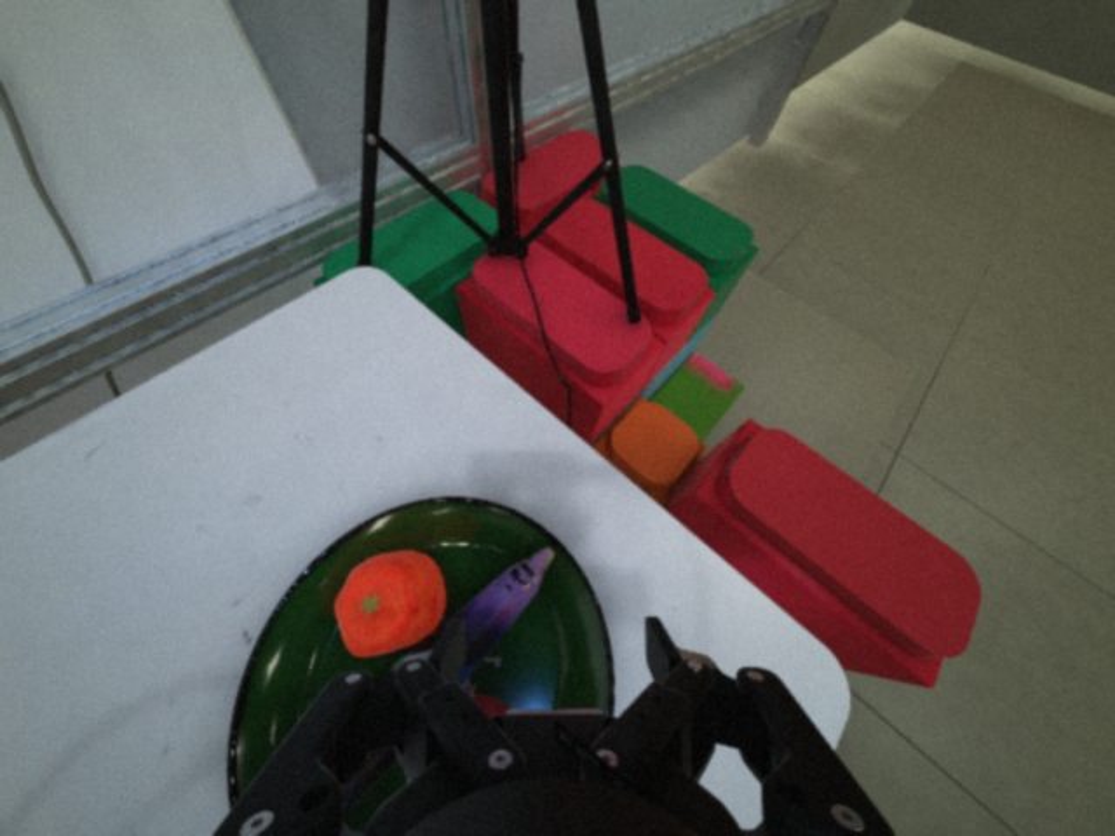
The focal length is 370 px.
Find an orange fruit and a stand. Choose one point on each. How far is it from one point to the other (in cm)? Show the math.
Orange fruit: pixel (398, 589), depth ≈ 22.2 cm
Stand: pixel (504, 244), depth ≈ 53.1 cm
Gap across the image ≈ 35.5 cm
Depth gap = 53.1 - 22.2 = 30.9 cm
Distance = sqrt(gap across the image^2 + depth gap^2) = sqrt(35.5^2 + 30.9^2) = 47.1 cm
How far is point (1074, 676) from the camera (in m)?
0.772
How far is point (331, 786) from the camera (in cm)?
8.5
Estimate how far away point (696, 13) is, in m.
0.922
